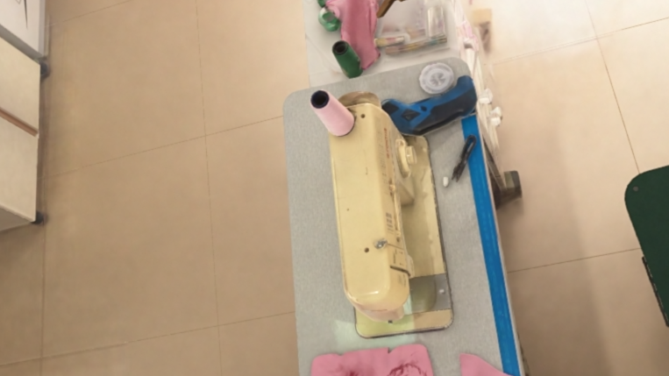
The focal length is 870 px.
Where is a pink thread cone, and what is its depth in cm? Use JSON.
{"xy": [334, 122], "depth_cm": 148.5}
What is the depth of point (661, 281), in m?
1.900
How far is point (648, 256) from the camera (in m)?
1.930
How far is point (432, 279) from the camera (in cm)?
158.8
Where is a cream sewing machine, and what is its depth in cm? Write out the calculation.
Location: (370, 173)
Edges: (368, 92), (403, 334)
Apparent span = √((403 - 368)² + (334 - 92)²) = 245 px
Actual span ≈ 44.5 cm
Distance = focal length · actual span / apparent span = 870 · 44.5 / 245 = 158.0 cm
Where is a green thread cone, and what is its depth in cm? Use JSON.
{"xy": [345, 59], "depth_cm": 178.8}
